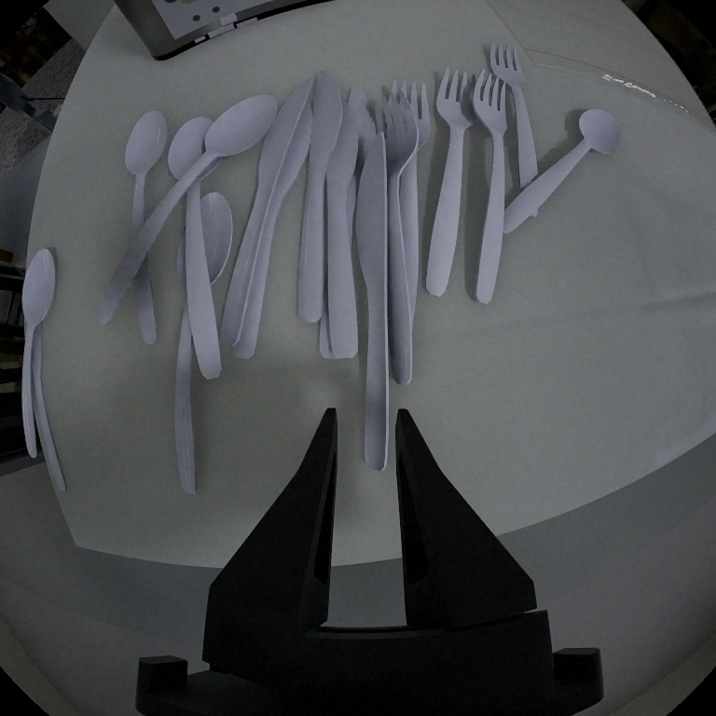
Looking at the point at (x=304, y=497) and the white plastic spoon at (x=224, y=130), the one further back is the white plastic spoon at (x=224, y=130).
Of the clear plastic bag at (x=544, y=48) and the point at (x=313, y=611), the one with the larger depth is the clear plastic bag at (x=544, y=48).
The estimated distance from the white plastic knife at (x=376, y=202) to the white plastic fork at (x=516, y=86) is 13.4 centimeters.
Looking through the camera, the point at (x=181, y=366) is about 13.4 centimeters away.
